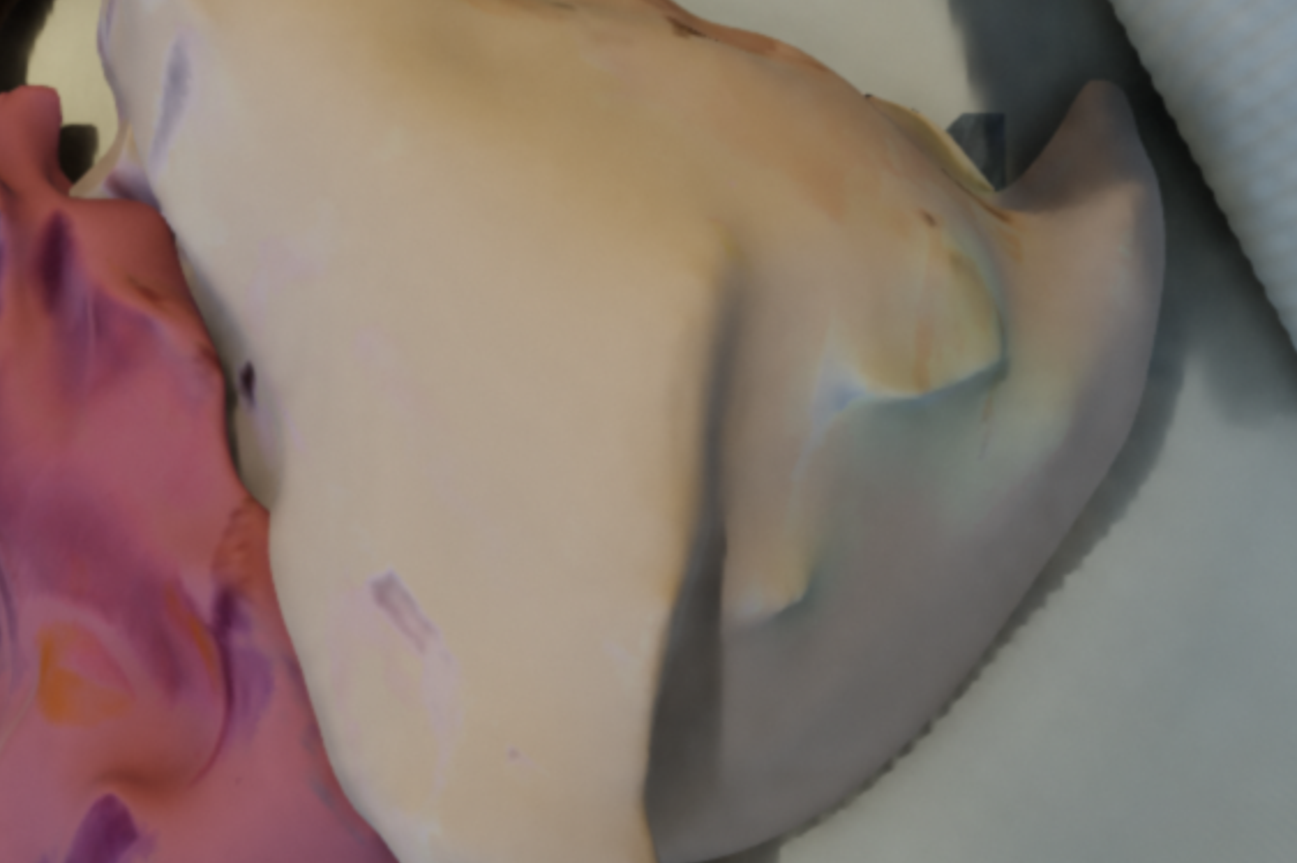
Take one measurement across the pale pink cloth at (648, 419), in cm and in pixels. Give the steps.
Actual size ≈ 23.2 cm
Opposite edges: (99, 57), (989, 644)
Apparent size = √((989 − 99)² + (644 − 57)²) = 1066 px
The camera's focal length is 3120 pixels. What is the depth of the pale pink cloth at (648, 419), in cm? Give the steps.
Distance from the camera = focal length × actual size / apparent size = 3120 × 23.2 / 1066 = 67.9 cm
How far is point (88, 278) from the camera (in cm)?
65.6
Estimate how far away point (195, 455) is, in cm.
64.5
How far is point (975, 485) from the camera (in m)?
0.656
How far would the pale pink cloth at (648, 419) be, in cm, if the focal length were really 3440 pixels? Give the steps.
Distance from the camera = focal length × actual size / apparent size = 3440 × 23.2 / 1066 = 74.9 cm
